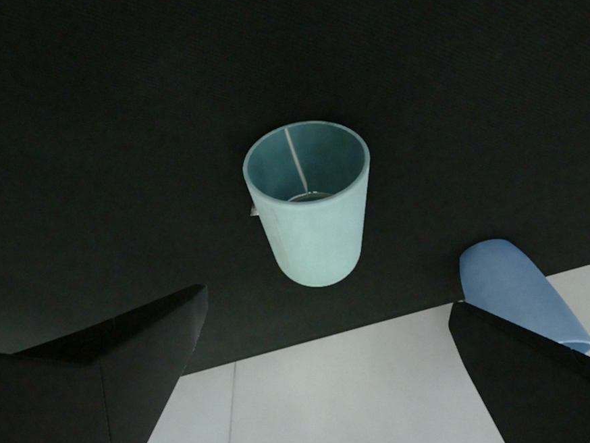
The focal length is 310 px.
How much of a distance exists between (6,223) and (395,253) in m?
0.344

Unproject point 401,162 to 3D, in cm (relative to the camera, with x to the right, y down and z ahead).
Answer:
(7.7, -4.3, 22.8)

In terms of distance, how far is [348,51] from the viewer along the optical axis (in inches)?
6.66

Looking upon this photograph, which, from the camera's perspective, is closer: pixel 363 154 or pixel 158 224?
pixel 363 154

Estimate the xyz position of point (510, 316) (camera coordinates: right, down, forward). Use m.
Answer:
(0.174, 0.077, 0.249)

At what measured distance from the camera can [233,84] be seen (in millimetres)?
180

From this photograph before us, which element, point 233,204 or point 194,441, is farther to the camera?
point 194,441

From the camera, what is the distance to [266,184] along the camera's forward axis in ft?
0.695

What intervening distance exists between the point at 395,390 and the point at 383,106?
0.361m

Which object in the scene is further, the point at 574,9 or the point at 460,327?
the point at 574,9

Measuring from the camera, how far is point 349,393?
428 millimetres

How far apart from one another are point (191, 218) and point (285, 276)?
0.414 feet

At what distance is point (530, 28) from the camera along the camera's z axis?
16.4cm

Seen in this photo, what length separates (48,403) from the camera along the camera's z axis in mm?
49

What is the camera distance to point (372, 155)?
222 mm

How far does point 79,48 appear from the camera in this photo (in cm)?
16.3

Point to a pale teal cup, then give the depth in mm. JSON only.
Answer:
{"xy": [327, 162], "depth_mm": 218}

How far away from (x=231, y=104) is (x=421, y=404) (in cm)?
39.4
